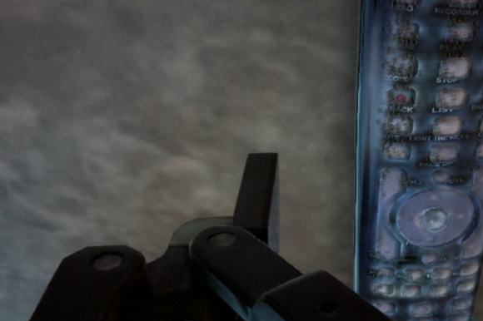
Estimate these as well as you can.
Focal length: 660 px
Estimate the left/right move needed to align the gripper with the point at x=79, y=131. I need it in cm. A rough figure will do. 11 centimeters left
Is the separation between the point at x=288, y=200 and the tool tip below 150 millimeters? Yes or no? yes
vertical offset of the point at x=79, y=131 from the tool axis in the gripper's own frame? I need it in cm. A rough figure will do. 1 centimeter down
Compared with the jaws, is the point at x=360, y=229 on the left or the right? left
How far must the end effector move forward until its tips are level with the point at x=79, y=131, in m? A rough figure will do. 0.05 meters
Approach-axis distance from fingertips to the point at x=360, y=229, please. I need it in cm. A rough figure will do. 4 centimeters
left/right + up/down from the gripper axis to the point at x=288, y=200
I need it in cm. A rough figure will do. 4 centimeters left; 4 centimeters down
